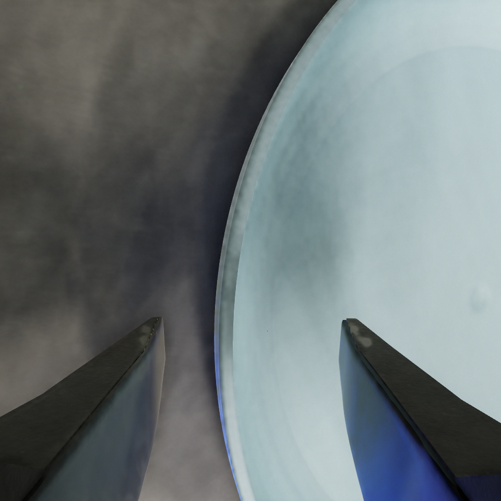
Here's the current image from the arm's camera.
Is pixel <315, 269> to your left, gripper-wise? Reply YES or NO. NO
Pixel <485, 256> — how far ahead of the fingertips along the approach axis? Close to 68 mm.
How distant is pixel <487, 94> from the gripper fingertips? I'd put it at 111 mm.
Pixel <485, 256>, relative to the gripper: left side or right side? Pixel <485, 256>? right.
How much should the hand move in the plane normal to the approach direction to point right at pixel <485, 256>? Move the gripper 67 mm to the right and 11 mm down.
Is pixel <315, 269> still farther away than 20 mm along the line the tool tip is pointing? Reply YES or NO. YES
